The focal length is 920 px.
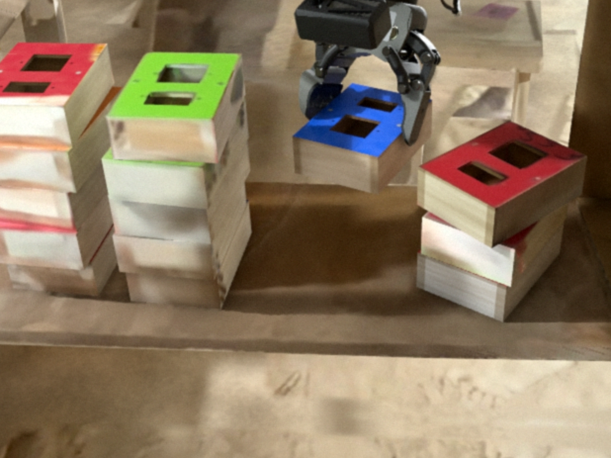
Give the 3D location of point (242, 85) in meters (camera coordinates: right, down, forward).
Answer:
(-0.052, -0.119, 0.765)

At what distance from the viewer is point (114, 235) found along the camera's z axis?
74.8cm

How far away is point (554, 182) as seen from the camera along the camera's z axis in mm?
729

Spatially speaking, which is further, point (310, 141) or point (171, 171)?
point (310, 141)

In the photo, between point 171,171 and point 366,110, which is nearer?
point 171,171

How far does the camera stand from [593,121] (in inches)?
32.83

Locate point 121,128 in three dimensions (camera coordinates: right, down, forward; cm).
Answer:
(-13.7, -7.5, 68.2)

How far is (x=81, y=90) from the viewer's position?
28.74 inches

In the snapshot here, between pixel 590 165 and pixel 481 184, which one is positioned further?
pixel 590 165

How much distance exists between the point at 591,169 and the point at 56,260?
1.618 feet

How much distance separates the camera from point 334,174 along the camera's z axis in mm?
790

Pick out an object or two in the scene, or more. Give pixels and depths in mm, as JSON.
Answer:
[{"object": "green block", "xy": [157, 127], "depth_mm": 678}, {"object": "red block", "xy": [540, 174], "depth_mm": 726}, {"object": "blue wooden block", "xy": [363, 153], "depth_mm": 761}]

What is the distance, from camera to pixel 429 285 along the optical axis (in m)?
0.785

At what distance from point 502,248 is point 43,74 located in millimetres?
391

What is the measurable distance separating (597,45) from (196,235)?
38.1 cm

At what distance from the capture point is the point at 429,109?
2.730ft

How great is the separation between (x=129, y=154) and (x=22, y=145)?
0.303 ft

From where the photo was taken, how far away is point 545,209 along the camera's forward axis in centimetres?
73.9
